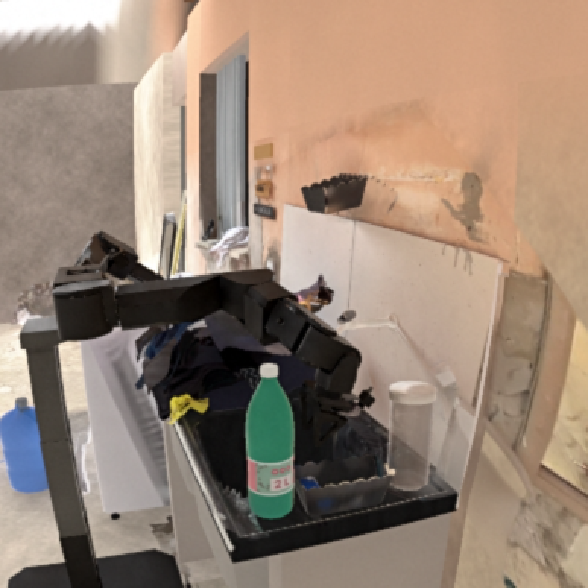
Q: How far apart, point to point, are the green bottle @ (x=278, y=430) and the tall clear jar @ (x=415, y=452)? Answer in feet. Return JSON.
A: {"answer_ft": 1.0}
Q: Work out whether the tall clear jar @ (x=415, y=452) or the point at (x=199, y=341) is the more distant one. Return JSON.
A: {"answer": "point at (x=199, y=341)"}
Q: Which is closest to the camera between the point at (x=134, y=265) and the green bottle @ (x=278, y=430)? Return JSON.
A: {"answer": "green bottle @ (x=278, y=430)"}
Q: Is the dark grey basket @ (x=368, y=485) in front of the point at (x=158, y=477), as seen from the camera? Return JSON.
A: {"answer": true}
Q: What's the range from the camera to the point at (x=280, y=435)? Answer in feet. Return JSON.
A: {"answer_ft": 3.2}
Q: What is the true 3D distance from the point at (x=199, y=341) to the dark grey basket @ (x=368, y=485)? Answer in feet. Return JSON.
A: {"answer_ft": 2.3}
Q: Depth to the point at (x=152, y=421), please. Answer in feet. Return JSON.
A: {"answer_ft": 7.7}
